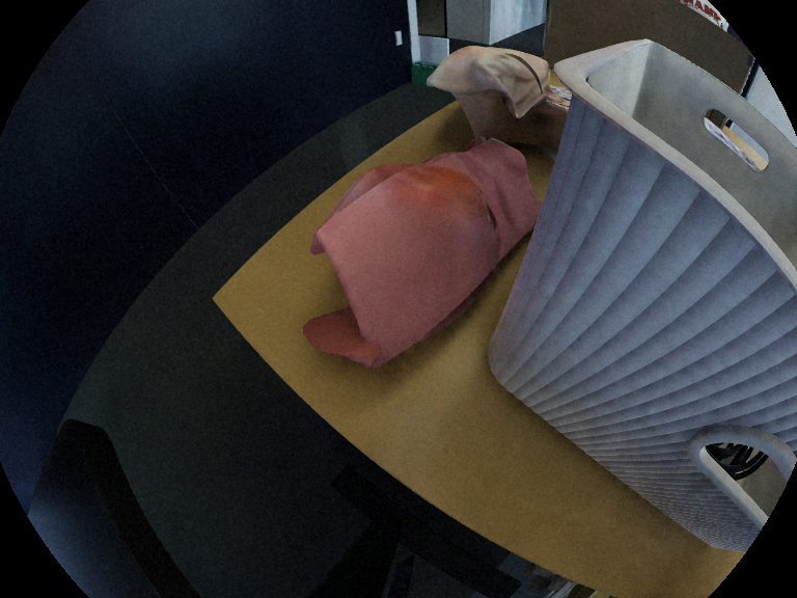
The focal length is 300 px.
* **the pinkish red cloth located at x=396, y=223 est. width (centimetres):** 9
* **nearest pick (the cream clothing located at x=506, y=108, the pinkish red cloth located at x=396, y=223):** pinkish red cloth
